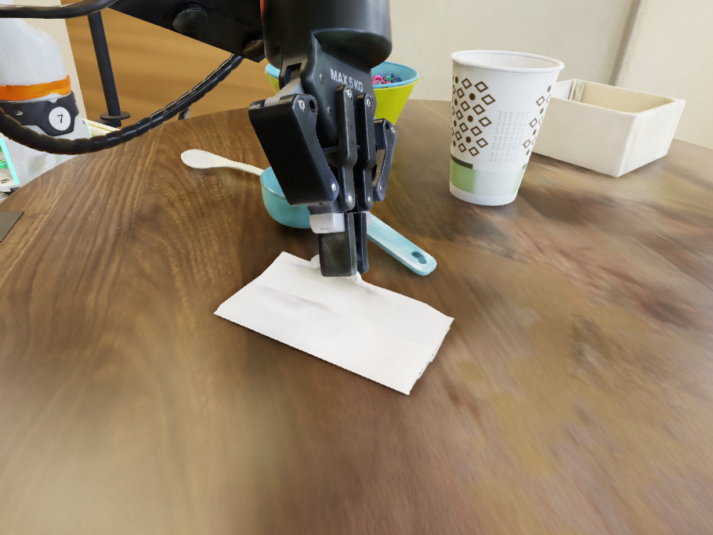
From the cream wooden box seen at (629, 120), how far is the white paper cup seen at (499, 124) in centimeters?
17.6 cm
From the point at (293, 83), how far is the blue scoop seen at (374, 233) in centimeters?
11.9 cm
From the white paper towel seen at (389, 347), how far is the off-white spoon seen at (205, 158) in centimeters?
32.0 cm
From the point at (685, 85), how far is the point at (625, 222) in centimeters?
164.5 cm
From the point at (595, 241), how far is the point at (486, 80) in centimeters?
14.8 cm
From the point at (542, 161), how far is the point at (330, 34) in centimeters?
35.5 cm
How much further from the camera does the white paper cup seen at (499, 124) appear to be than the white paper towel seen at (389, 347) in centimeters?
12.8 cm
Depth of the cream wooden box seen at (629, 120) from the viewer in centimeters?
47.9 cm
